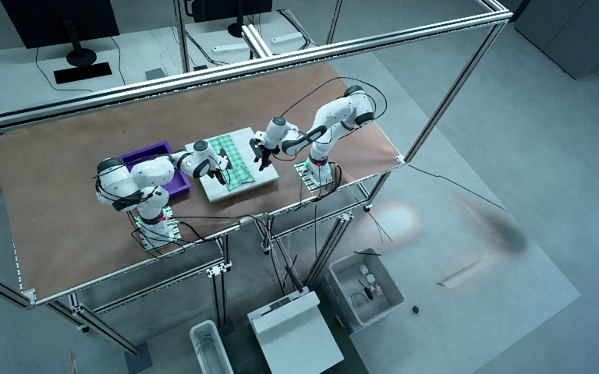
Let me know the depth of the surface at [55, 38]. Use meters. Number only.
2.49
what depth is the keyboard at pixel [62, 79] at
Use meters. Number only.
2.52
how far away is the crate at pixel [345, 286] from the camera in this shot
Use meters. Number only.
2.61
What's the depth of the surface at [265, 175] in this frame? Use meters. Number only.
2.26
How far is the surface at [216, 305] located from the power strip at pixel [222, 50]? Use meters. Number only.
1.99
How far away from the viewer does the surface at [175, 312] sit? Use meters. Number only.
2.52
Depth reading at the power strip at pixel [222, 50]? Use meters. Number only.
2.93
